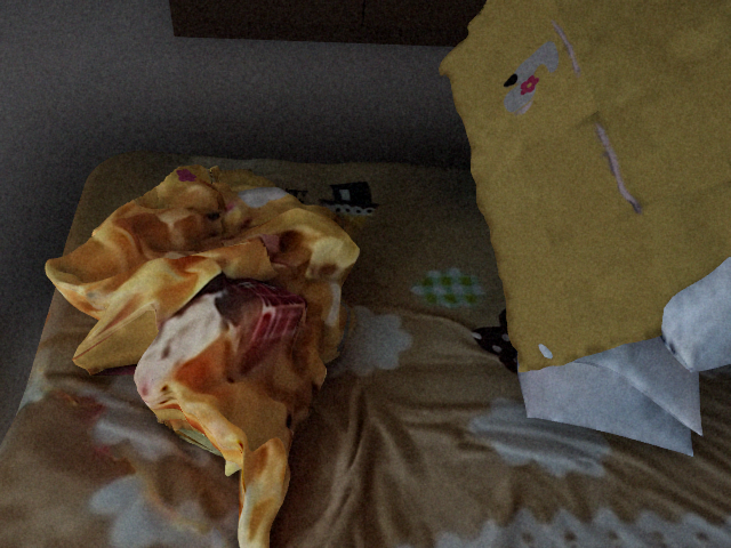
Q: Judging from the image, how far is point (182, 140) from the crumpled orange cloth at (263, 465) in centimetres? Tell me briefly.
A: Around 122.9 centimetres, point to point.
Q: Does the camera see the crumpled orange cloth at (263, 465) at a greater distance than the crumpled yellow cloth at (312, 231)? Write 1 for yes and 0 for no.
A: 0
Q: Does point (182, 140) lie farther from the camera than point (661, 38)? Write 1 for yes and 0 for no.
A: 1
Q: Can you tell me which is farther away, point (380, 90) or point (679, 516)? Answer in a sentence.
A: Point (380, 90) is deeper.
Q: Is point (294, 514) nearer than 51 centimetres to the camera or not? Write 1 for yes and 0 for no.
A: 0
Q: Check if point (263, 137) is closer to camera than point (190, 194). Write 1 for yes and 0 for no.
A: 0
